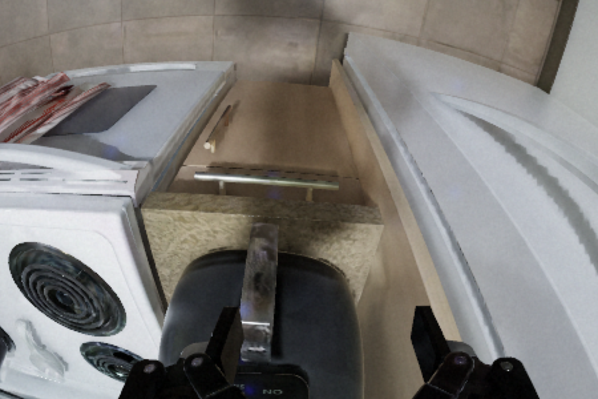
I need to point straight at the fridge door at (530, 216). How much left/right, how much up/down (cm)? A rough figure will do. Number only. Positive means left and up.
[-15, 3]
Checking alignment with pixel (188, 189): does the arm go left or right?
left
How far to go forward till I'm level with the fridge door at (530, 216) (cm)? A rough figure will do. Number only.
6
Looking at the wrist camera feed, what's the up/down separation between pixel (417, 101) and the gripper's pointing line (cm)? A rough figure will do. Number only. Use signs: + is up.
11
To get the tool pointing straight at pixel (509, 168), which way do I go and by how much (cm)? A rough figure will do. Number only. Use signs: + is left and up.
[-17, 5]
